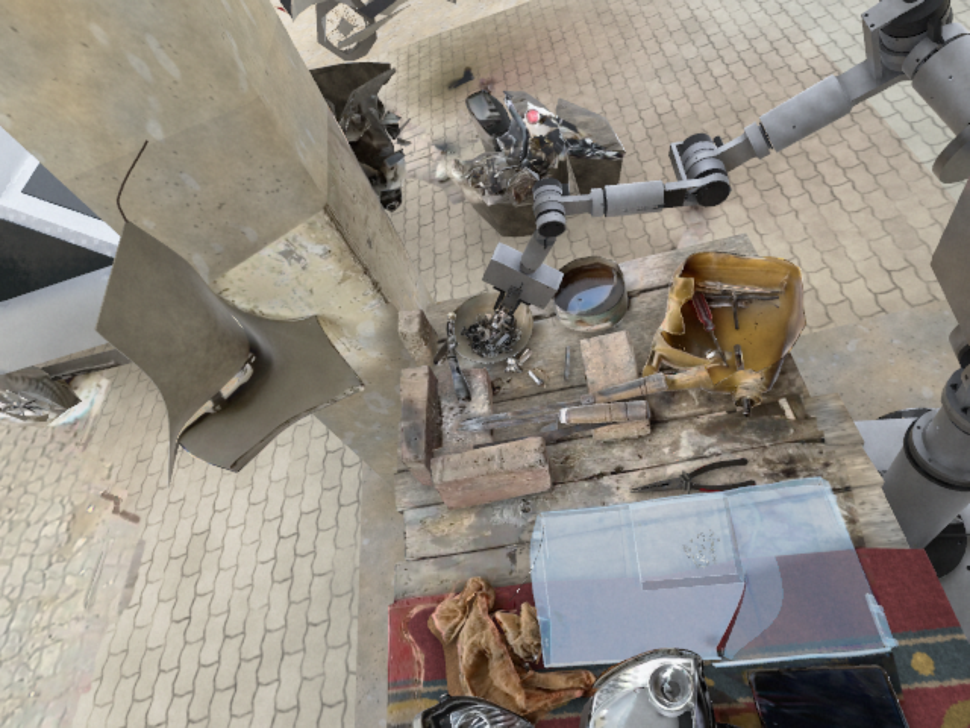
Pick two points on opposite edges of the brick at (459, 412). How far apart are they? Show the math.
Real span ≈ 11.4 cm
Edges: (436, 413), (492, 411)
Span in the image = √((492 - 436)² + (413 - 411)²) = 56 px
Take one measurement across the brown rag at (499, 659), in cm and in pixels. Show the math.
Real span ≈ 21.7 cm
Edges: (447, 600), (542, 708)
Span in the image = √((542 - 447)² + (708 - 600)²) = 144 px
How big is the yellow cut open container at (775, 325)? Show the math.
Real span ≈ 23.1 cm
Edges: (667, 306), (792, 345)
Span in the image = √((792 - 667)² + (345 - 306)²) = 131 px
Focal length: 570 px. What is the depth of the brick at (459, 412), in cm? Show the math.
Distance from the camera = focal length × real span / span in the image = 570 × 11.4 / 56 = 116.0 cm
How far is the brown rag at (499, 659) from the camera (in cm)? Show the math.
Distance from the camera = focal length × real span / span in the image = 570 × 21.7 / 144 = 85.9 cm
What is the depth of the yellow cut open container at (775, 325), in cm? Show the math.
Distance from the camera = focal length × real span / span in the image = 570 × 23.1 / 131 = 100.5 cm
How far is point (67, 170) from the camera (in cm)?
95.7
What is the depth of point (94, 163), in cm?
95.6
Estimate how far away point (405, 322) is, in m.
1.252
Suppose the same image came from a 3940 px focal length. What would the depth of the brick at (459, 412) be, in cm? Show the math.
Distance from the camera = focal length × real span / span in the image = 3940 × 11.4 / 56 = 802.1 cm
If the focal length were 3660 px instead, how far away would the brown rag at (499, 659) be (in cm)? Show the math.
Distance from the camera = focal length × real span / span in the image = 3660 × 21.7 / 144 = 551.5 cm
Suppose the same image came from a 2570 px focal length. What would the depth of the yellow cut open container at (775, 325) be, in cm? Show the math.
Distance from the camera = focal length × real span / span in the image = 2570 × 23.1 / 131 = 453.2 cm
